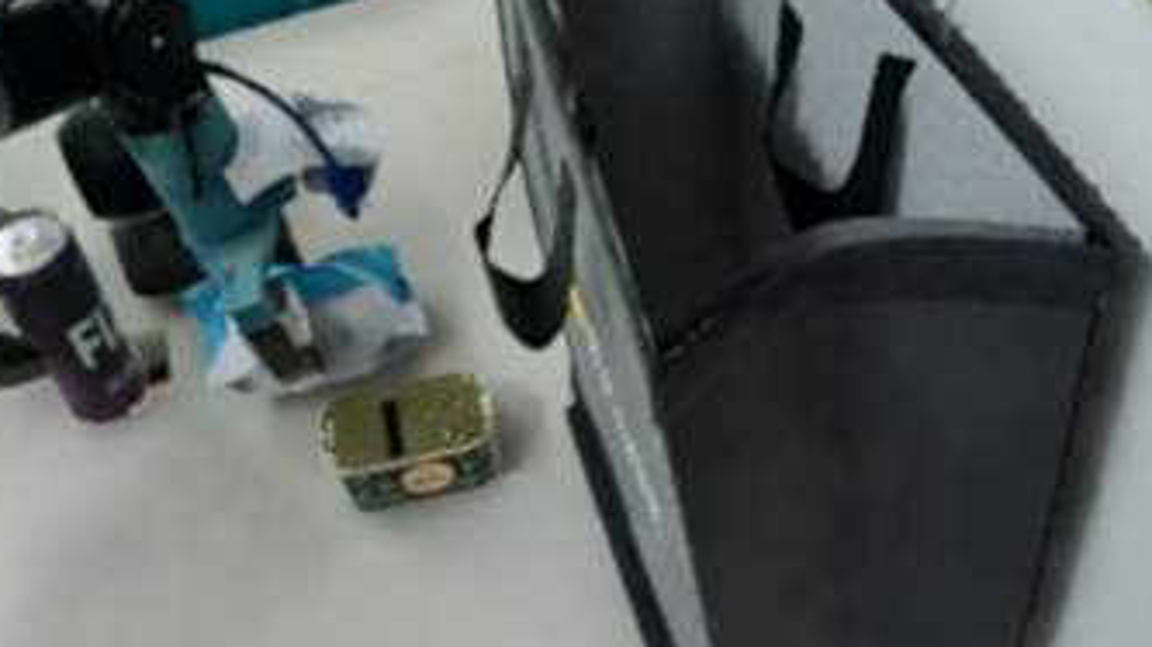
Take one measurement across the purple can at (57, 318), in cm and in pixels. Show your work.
Physical size ≈ 5.5 cm
Opposite edges: (24, 337), (106, 293)
Apparent size = √((106 - 24)² + (337 - 293)²) = 93 px
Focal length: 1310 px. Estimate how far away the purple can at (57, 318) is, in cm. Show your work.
Depth = focal length · physical size / apparent size = 1310 · 5.5 / 93 = 77.5 cm
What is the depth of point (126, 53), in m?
0.641
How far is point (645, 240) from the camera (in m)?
0.692
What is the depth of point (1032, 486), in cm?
42.5
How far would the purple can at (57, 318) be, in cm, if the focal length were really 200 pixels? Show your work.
Depth = focal length · physical size / apparent size = 200 · 5.5 / 93 = 11.8 cm
